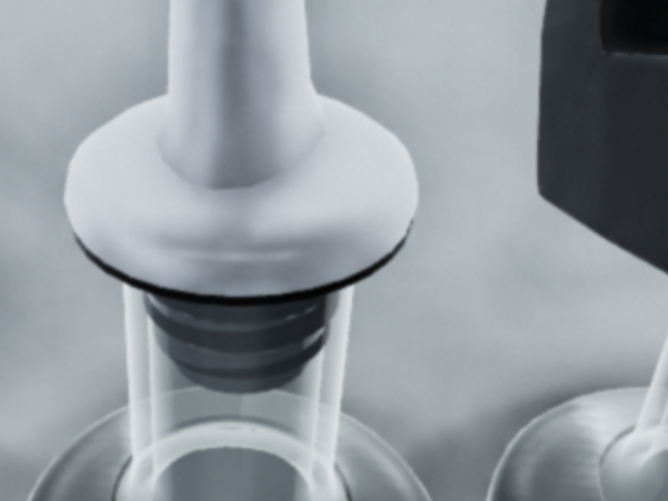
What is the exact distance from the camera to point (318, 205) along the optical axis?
0.09 meters

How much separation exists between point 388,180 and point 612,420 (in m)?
0.07

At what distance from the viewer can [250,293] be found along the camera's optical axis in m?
0.09

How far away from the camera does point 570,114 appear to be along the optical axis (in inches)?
2.74

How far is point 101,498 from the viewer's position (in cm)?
12.7

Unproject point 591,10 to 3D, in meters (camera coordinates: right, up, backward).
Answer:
(0.015, 0.014, -0.067)

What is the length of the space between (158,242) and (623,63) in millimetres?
43

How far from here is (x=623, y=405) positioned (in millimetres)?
152

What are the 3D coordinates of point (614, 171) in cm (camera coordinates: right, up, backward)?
(1.5, 0.4, -6.0)

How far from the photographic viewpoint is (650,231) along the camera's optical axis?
2.12 inches

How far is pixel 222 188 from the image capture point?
92 millimetres

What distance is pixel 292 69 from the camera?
0.303ft

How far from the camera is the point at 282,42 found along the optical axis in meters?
0.09

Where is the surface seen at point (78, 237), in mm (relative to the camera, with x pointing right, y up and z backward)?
(-24, 1, -97)
